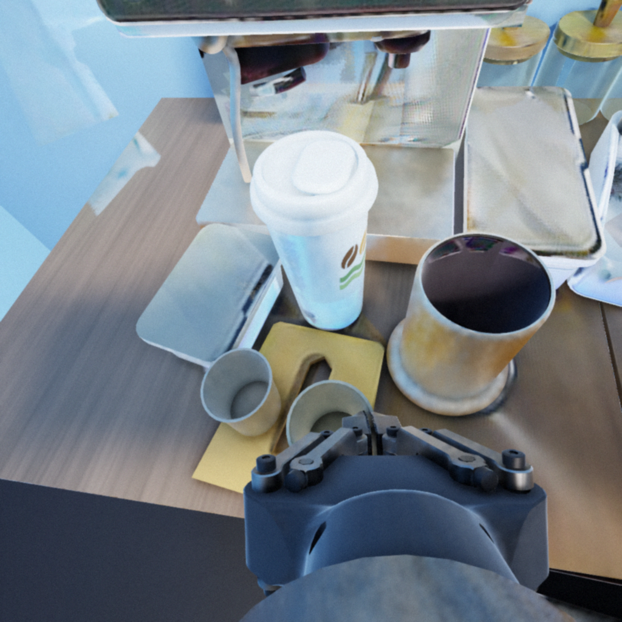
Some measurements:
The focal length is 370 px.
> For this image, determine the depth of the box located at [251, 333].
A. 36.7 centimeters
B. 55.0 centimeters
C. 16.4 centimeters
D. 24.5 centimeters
A
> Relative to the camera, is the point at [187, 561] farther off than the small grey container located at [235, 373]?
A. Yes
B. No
A
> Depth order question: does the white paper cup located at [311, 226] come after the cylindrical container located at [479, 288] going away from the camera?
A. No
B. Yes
A
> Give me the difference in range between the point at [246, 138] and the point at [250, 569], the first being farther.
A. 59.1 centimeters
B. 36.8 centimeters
B
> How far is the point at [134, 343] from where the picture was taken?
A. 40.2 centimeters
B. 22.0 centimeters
A
